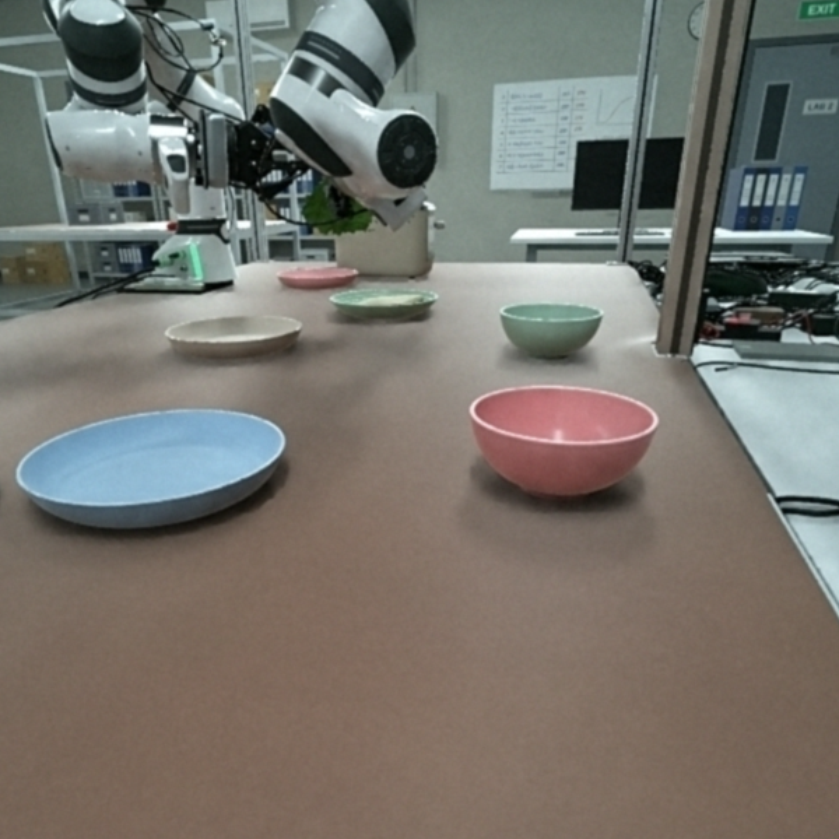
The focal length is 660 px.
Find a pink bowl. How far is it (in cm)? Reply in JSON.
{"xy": [611, 429], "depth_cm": 52.4}
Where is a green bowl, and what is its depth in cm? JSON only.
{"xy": [532, 322], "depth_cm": 83.1}
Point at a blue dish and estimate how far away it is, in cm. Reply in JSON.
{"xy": [155, 483], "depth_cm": 51.9}
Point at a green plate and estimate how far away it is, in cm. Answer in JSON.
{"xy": [383, 311], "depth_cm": 113.8}
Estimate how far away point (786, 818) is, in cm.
23.9
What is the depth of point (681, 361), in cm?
81.7
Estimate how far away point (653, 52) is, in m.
1.698
